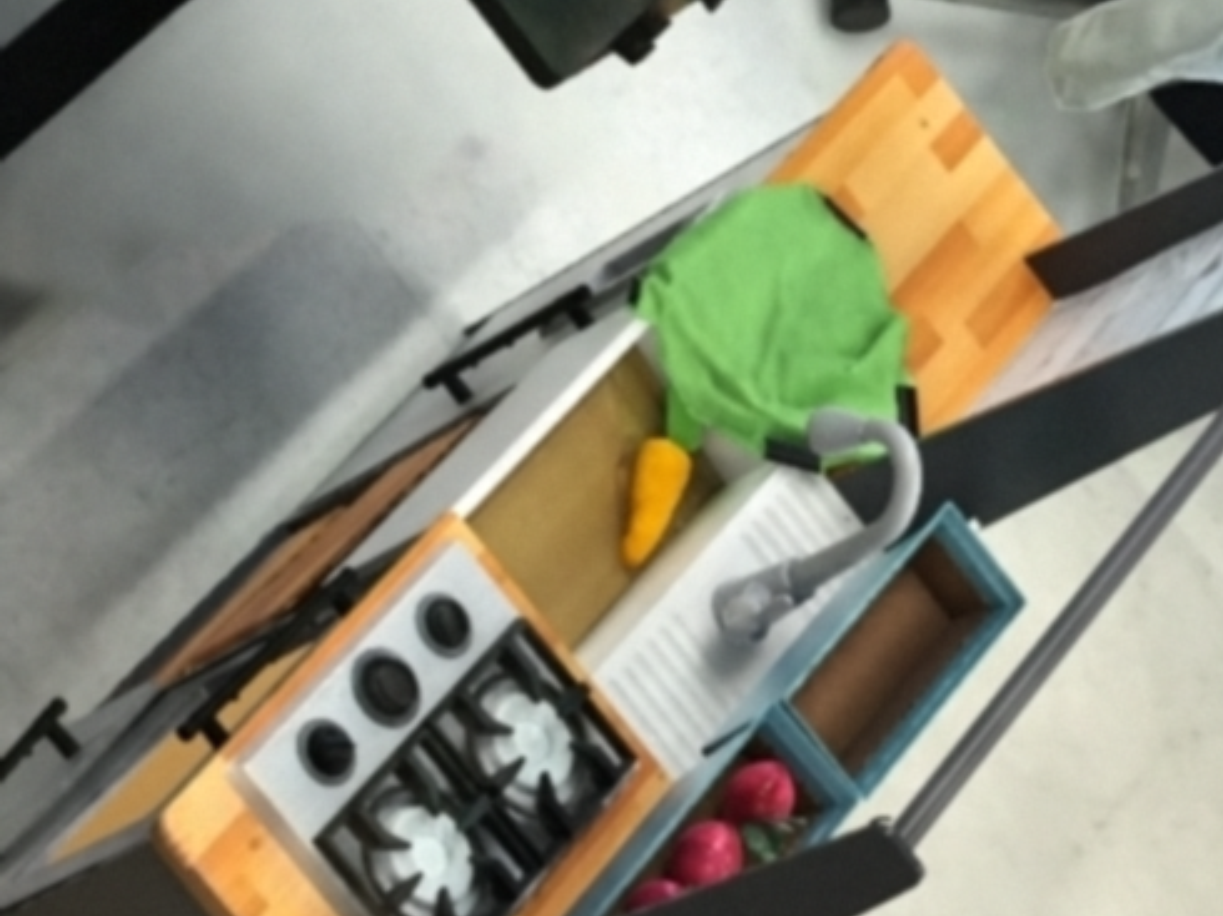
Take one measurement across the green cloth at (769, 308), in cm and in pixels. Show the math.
True span ≈ 23.1 cm
Edges: (710, 212), (862, 461)
Span in pixels = sqrt((862 - 710)^2 + (461 - 212)^2) = 292 px
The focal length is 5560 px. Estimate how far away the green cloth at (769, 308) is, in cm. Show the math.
Depth = focal length * true span / span in pixels = 5560 * 23.1 / 292 = 439.8 cm
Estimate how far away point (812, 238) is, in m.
4.380
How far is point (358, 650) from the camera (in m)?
3.922
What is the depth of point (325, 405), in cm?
477.0
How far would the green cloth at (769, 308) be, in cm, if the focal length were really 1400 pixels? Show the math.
Depth = focal length * true span / span in pixels = 1400 * 23.1 / 292 = 110.8 cm
